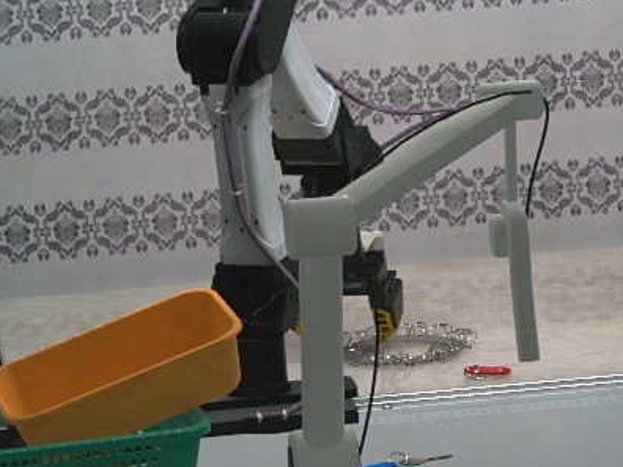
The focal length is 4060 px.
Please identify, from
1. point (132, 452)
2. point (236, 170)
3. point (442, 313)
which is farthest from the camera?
point (442, 313)

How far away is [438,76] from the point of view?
4953 mm

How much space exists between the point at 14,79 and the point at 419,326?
673 millimetres

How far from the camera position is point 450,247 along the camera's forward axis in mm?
4987

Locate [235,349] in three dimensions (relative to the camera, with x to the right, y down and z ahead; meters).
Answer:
(-0.070, 0.106, 3.712)

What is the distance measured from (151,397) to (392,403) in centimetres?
55.8

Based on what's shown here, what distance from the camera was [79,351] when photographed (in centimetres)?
379.7

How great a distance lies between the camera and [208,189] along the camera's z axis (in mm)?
4941

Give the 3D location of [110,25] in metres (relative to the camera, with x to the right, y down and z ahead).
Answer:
(-0.241, -0.250, 4.895)

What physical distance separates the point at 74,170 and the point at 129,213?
0.09 meters

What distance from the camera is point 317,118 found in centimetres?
424.2

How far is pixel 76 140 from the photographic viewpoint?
193.38 inches

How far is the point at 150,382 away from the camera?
3.69 metres

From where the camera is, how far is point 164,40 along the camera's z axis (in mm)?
4906

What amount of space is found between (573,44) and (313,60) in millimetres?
320

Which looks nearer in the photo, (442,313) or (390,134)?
(442,313)

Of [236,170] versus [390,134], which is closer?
[236,170]
